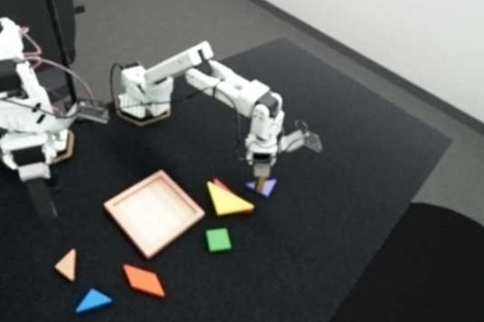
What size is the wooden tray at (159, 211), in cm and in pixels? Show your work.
Physical span ≈ 12.4 cm
Edge pixels: (125, 232), (181, 189)
Span in the image = √((181 - 125)² + (232 - 189)²) = 71 px
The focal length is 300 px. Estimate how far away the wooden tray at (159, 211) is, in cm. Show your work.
Distance from the camera = focal length · physical span / span in the image = 300 · 12.4 / 71 = 52.4 cm
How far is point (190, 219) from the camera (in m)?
0.511
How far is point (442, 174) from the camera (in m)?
1.857
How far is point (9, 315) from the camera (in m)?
0.392
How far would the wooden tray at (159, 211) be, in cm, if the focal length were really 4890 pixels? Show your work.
Distance from the camera = focal length · physical span / span in the image = 4890 · 12.4 / 71 = 854.0 cm
